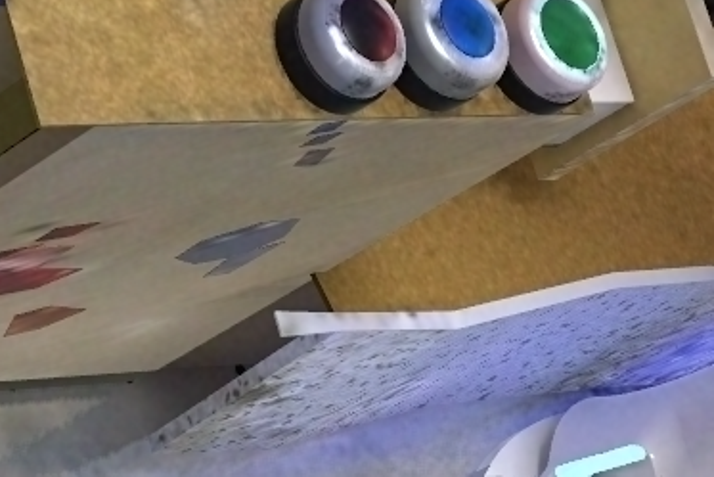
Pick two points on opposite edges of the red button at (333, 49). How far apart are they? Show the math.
Physical span ~ 7.0 cm
Opposite edges: (289, 79), (392, 10)
Apparent span = sqrt((392 - 289)**2 + (79 - 10)**2) = 124 px
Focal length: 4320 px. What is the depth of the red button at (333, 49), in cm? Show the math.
Distance = focal length * physical span / apparent span = 4320 * 7.0 / 124 = 243.9 cm
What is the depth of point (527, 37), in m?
2.377
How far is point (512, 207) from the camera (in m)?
2.737
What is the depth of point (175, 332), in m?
2.639
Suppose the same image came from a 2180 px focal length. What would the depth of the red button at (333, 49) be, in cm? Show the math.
Distance = focal length * physical span / apparent span = 2180 * 7.0 / 124 = 123.1 cm
